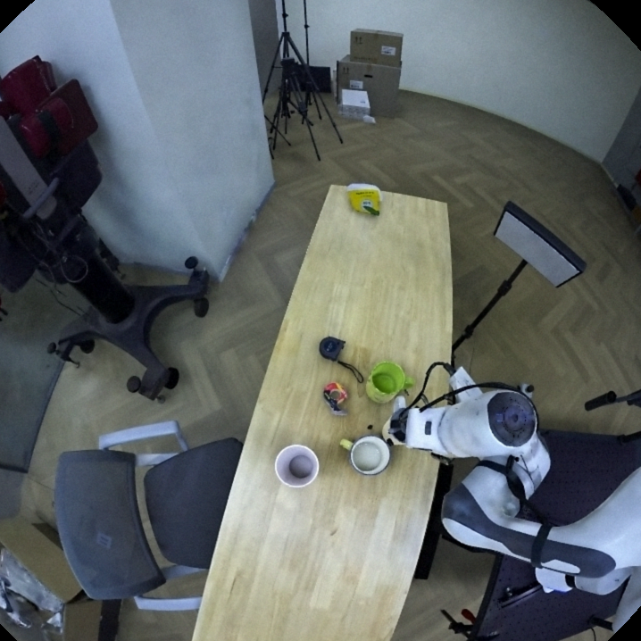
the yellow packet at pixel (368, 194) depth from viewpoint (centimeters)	110
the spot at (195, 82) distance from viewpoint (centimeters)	95
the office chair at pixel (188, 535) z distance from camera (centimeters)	75
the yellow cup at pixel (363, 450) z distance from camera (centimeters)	69
